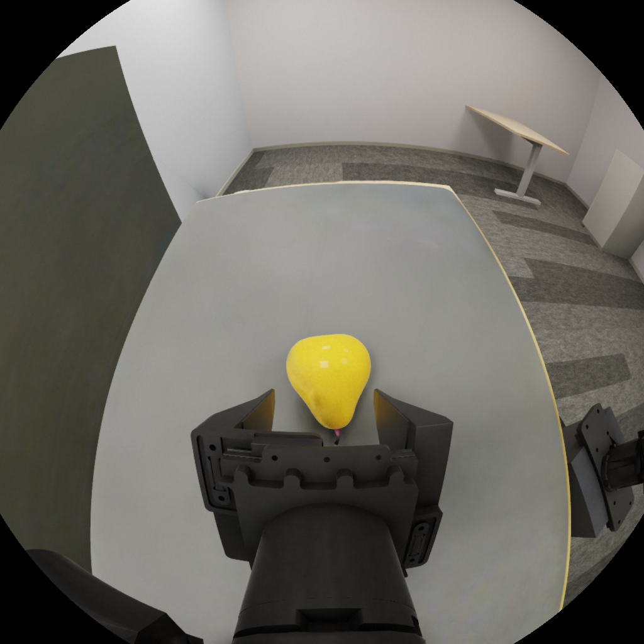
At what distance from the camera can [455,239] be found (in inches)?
15.33

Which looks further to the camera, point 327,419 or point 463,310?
point 463,310

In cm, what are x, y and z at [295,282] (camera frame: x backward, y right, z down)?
(-35.0, -3.6, -5.5)

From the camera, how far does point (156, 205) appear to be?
1.952 ft

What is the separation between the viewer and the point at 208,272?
1.237ft

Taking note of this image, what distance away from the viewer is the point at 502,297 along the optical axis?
0.316 meters

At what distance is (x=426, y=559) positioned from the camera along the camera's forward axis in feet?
0.326

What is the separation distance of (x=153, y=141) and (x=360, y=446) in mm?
1839

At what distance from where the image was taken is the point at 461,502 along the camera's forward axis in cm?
18.4

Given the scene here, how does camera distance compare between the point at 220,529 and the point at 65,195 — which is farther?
the point at 65,195

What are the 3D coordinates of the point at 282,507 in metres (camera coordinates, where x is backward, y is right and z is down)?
(-0.083, -0.016, 0.073)

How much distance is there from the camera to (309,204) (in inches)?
18.25

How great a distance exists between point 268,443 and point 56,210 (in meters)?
0.573

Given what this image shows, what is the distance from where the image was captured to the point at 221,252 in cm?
40.1

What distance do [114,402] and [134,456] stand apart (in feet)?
0.289

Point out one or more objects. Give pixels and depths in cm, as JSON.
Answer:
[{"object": "yellow pear", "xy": [335, 390], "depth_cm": 20.4}]

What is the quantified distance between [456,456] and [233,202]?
0.589 meters
